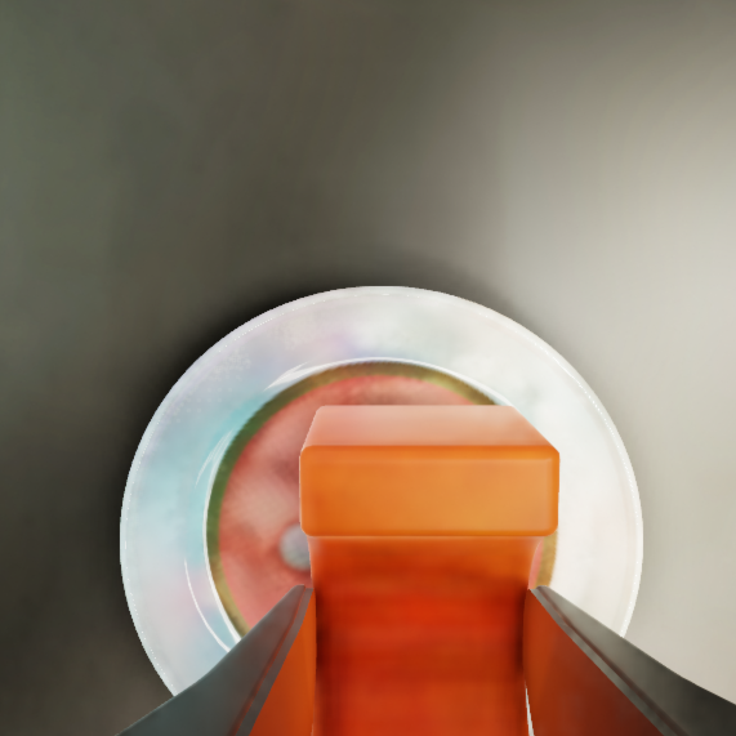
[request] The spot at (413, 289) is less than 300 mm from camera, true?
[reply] Yep
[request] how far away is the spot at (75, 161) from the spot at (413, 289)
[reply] My estimate is 64 mm.
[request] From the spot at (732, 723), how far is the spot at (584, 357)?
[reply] Around 90 mm.
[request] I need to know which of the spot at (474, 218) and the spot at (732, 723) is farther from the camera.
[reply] The spot at (474, 218) is the farther one.
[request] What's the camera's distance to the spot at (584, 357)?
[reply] Estimated at 147 mm.
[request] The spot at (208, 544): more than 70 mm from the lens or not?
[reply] Yep
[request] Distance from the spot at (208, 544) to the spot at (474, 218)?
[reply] ~74 mm
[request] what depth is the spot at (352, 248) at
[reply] 145 mm, roughly.
